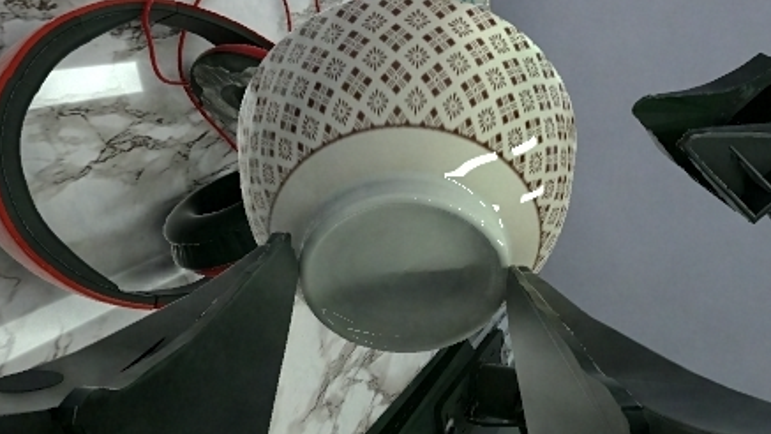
Is the red headphones at x=223, y=231 less than 0.3 m from where the fingers end?
yes
